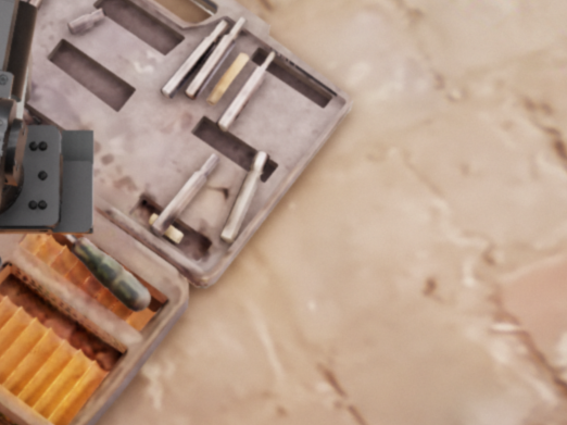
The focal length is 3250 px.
**Question:** How far back from the lens is the green-handled screwdriver at column 109, row 267?
**Answer:** Around 7.7 ft.

**Question:** Depth reading at the thin yellowish rod at column 224, row 80?
**Answer:** Around 7.9 ft.

**Question:** What is the direct line distance between the green-handled screwdriver at column 109, row 267 and pixel column 77, row 115?
**Answer:** Around 0.4 ft.

**Question:** Tell me the distance from the camera to pixel column 77, row 115.
**Answer:** Around 7.9 ft.

**Question:** Along the optical axis, what's the offset from pixel column 24, row 130 to pixel column 205, row 102?
**Answer:** Around 1.5 ft.

**Question:** Depth of pixel column 248, row 49 from the viewer?
**Answer:** Around 8.0 ft.

**Question:** Estimate depth: pixel column 253, row 334.
**Answer:** Around 7.7 ft.

